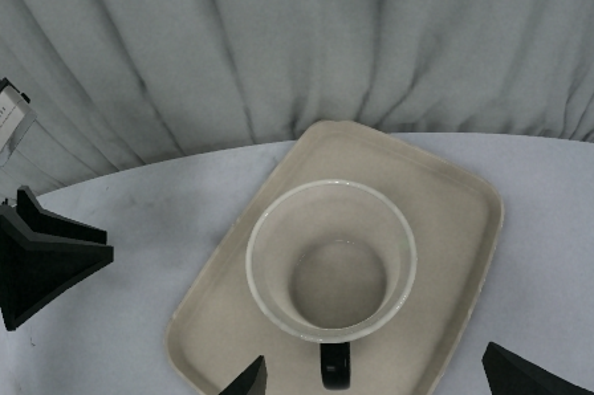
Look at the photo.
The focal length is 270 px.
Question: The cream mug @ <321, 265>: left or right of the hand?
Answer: Left.

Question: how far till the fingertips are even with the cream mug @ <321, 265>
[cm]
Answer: ~10.5 centimeters.

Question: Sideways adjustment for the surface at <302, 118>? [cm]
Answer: Left by 4.1 centimeters.

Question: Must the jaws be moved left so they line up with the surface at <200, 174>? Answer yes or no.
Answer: Yes.

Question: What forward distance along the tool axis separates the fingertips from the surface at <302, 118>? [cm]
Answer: ~18.6 centimeters.

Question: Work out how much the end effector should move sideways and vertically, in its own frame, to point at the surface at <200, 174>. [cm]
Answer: Left by 14.2 centimeters, then up by 4.9 centimeters.

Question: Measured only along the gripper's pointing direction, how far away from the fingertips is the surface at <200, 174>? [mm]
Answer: ~182 millimeters.

